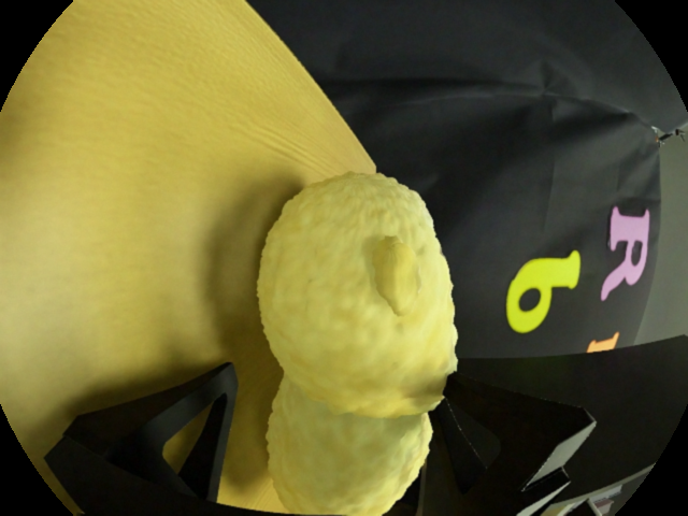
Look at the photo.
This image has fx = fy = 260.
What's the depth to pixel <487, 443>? 8.5 inches
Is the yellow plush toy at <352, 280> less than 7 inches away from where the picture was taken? yes
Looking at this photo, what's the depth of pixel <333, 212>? 3.7 inches
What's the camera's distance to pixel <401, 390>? 3.1 inches
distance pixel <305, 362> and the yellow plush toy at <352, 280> 1.3 inches
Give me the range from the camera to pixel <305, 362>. 3.2 inches
